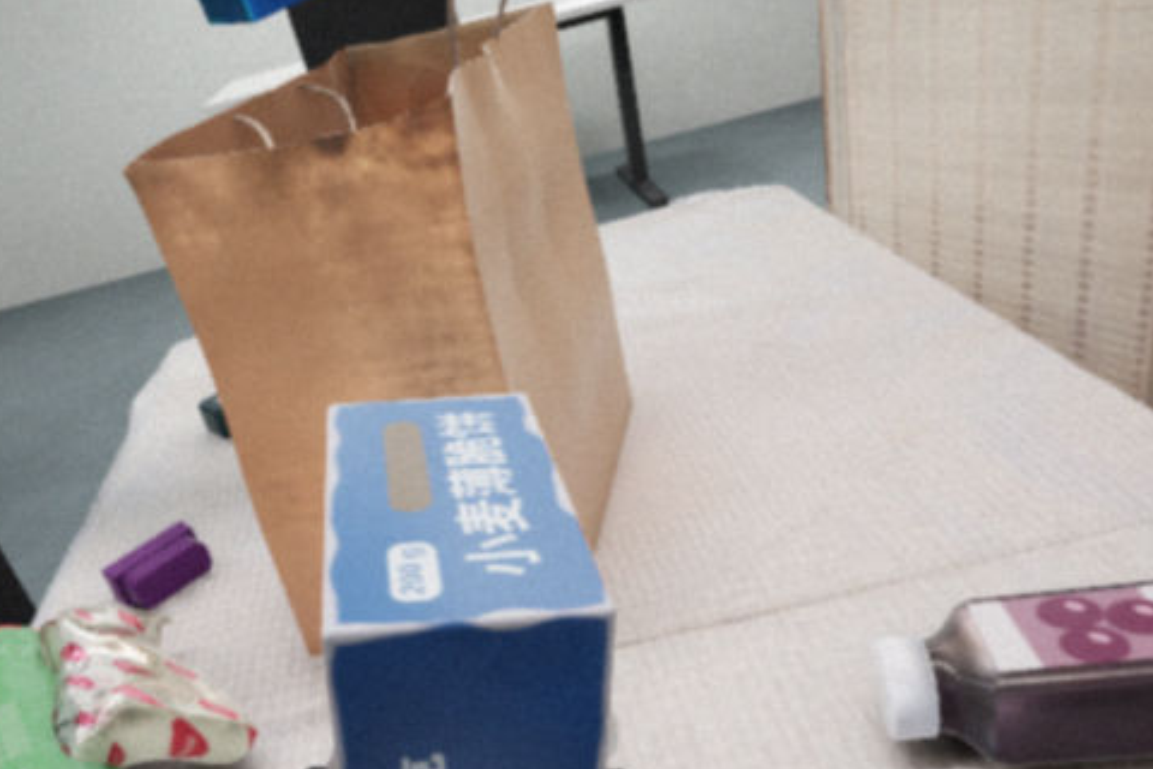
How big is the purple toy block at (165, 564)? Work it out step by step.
True size ≈ 6.5 cm
Edges: (115, 596), (200, 543)
Apparent size = √((200 - 115)² + (596 - 543)²) = 100 px
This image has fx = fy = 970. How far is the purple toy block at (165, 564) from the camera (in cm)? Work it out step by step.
Depth = focal length · true size / apparent size = 970 · 6.5 / 100 = 63.0 cm
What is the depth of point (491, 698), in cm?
16.5
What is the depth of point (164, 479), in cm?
80.8
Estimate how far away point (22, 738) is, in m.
0.44
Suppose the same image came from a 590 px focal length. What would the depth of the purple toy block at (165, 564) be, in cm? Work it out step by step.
Depth = focal length · true size / apparent size = 590 · 6.5 / 100 = 38.4 cm
